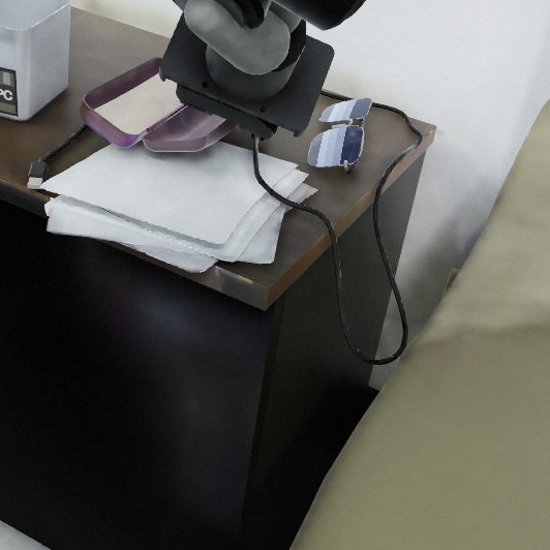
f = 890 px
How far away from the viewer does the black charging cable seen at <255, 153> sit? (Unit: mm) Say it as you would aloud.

Six hundred fifty-six millimetres

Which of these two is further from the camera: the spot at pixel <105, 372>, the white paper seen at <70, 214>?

The spot at pixel <105, 372>

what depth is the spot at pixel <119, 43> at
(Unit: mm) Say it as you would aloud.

Eight hundred forty-six millimetres

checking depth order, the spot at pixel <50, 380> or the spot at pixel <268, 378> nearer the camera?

The spot at pixel <268, 378>

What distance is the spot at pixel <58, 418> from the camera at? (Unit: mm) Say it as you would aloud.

Seven hundred forty-five millimetres

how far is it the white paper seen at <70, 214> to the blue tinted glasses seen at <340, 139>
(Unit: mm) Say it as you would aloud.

Two hundred thirty-one millimetres

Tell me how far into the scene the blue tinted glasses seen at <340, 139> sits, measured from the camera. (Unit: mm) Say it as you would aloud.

Six hundred ninety-nine millimetres

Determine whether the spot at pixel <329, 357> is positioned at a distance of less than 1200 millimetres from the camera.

Yes

